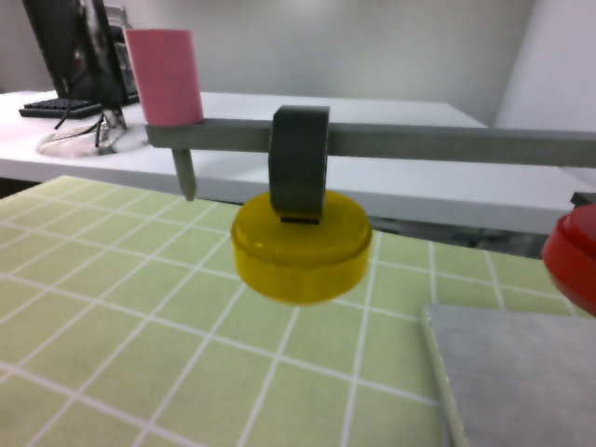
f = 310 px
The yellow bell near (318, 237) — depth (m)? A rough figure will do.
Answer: The distance from the camera to the yellow bell near (318, 237) is 0.09 m.
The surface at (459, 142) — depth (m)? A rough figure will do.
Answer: The distance from the camera to the surface at (459, 142) is 0.08 m.
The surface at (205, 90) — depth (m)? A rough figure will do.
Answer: The distance from the camera to the surface at (205, 90) is 1.03 m.
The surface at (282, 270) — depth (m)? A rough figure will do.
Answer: The distance from the camera to the surface at (282, 270) is 0.08 m.
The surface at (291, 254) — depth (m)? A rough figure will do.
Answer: The distance from the camera to the surface at (291, 254) is 0.08 m.
